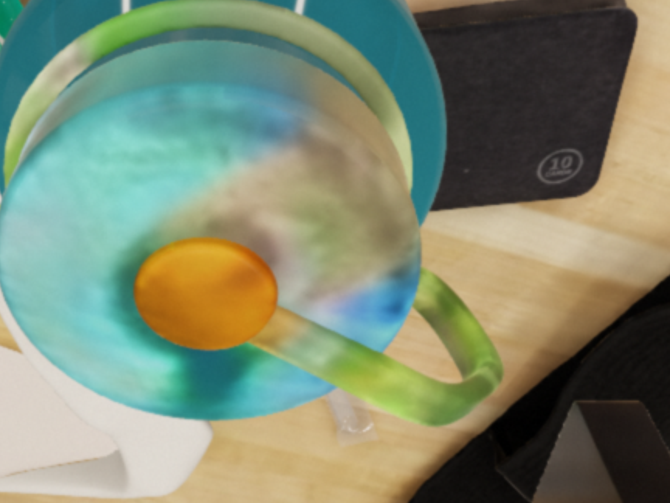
(1) Depth estimate for the spot at pixel (x=341, y=457), please. Give it in cm.
Solution: 47.9 cm.
(2) checking depth order, the spot at pixel (x=619, y=5) or the spot at pixel (x=53, y=328) nearer the camera?
Solution: The spot at pixel (x=53, y=328).
(3) Is the spot at pixel (x=490, y=95) in excess of 42 cm from the lens? (Y/N)
Solution: N.
(4) Range to the spot at pixel (x=191, y=64) in cm?
Solution: 10.1 cm.
(5) Find the depth of the spot at pixel (x=278, y=56). Give it in cm.
Solution: 10.9 cm.
(6) How far is the spot at pixel (x=53, y=328) away from the spot at pixel (x=341, y=457) in cm?
Solution: 38.5 cm.
(7) How far is the spot at pixel (x=72, y=134) from me, looking through this camera in cm?
Solution: 9.7 cm.
